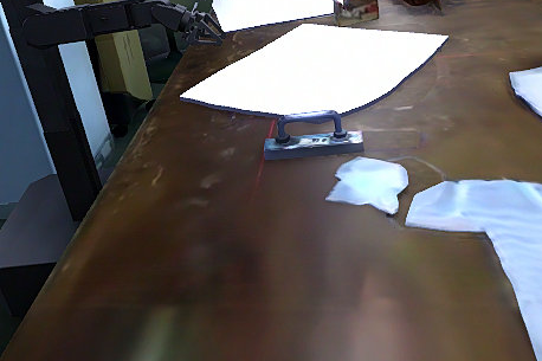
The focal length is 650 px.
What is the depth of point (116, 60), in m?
3.17
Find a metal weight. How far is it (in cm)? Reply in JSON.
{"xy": [275, 146], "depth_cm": 125.4}
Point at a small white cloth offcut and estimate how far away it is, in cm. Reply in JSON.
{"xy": [367, 176], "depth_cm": 114.9}
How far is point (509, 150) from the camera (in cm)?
118.8
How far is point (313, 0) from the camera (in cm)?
215.9
